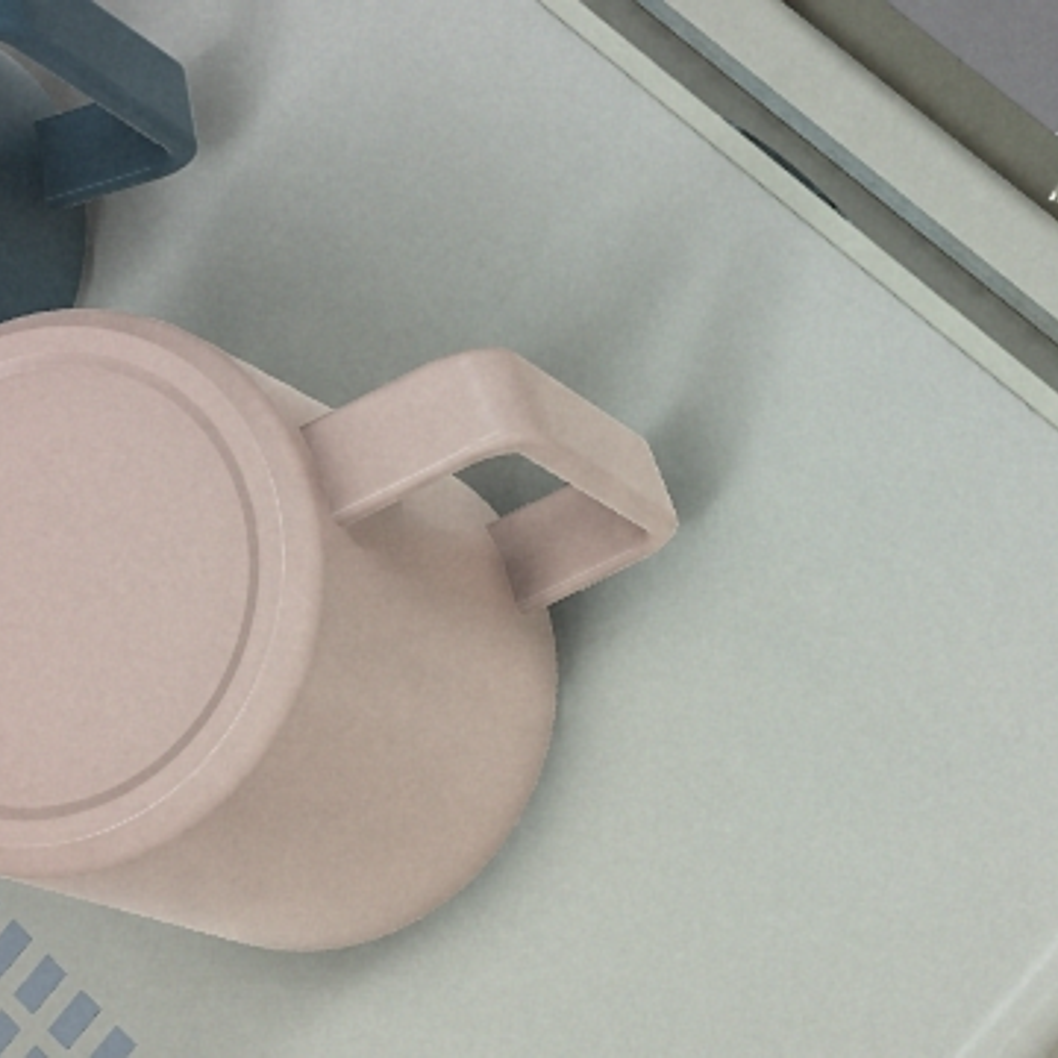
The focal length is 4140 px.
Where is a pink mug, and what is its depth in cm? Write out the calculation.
Location: (27, 518)
Endpoints: (140, 913), (284, 382)
Apparent size = √((284 − 140)² + (913 − 382)²) = 550 px
Physical size ≈ 7.7 cm
Distance from the camera = focal length × physical size / apparent size = 4140 × 7.7 / 550 = 58.0 cm
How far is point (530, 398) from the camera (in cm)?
55.9
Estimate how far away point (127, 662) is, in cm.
55.3
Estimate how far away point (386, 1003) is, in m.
0.632
